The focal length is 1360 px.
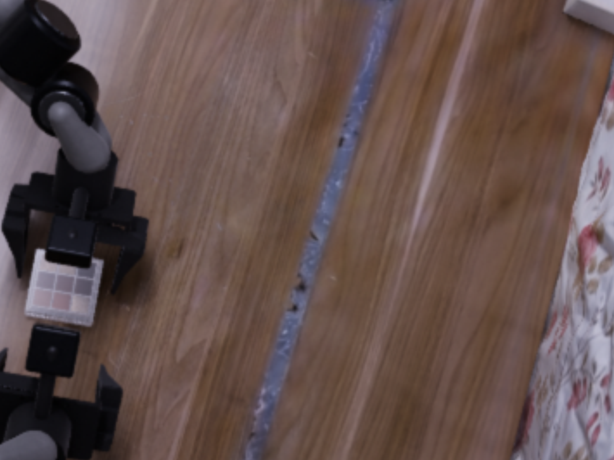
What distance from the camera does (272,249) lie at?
1.46 metres

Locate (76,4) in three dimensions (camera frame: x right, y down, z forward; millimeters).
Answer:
(-245, -241, 1489)

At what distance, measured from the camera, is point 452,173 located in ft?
5.00

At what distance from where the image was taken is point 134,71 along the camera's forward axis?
148.2cm

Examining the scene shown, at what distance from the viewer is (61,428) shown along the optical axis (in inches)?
48.25

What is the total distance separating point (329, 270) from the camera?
146.8 cm

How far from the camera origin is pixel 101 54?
1.48 m

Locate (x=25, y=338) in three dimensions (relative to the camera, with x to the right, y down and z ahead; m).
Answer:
(-0.284, 0.110, 1.391)

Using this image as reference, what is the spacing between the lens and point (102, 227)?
1318 millimetres

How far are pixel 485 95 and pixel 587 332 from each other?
0.38 meters

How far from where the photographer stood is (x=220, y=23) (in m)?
1.51

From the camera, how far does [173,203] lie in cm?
145.5

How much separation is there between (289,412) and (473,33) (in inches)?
19.29

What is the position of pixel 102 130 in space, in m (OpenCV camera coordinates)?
(-0.193, -0.094, 1.311)
